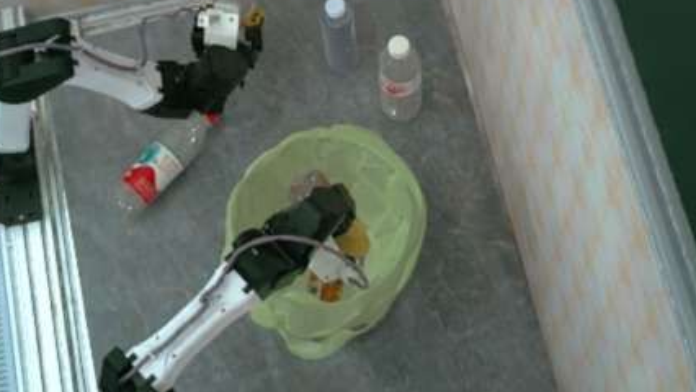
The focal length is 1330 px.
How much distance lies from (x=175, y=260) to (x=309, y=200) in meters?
0.473

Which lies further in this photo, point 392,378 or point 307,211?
point 392,378

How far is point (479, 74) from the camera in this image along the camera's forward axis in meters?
2.172

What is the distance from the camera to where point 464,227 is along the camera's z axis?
7.052ft

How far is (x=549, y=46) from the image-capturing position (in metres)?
1.578

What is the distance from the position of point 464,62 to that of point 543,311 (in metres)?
0.467

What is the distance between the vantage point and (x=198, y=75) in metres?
1.990

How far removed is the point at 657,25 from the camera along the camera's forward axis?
3.118 m

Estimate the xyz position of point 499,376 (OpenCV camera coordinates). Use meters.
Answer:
(0.232, 0.277, 2.064)

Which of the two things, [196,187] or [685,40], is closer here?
[196,187]

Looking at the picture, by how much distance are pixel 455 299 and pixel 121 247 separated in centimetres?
54.9

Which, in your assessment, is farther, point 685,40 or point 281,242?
point 685,40

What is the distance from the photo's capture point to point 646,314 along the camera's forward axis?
138.6 cm

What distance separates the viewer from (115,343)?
6.930 ft

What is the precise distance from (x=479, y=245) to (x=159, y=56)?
644 millimetres

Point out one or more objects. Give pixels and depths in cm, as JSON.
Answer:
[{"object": "blue plastic bottle", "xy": [345, 59], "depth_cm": 220.2}]

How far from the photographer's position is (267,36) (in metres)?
2.288

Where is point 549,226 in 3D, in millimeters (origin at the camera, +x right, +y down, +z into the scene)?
(280, 42, 1861)
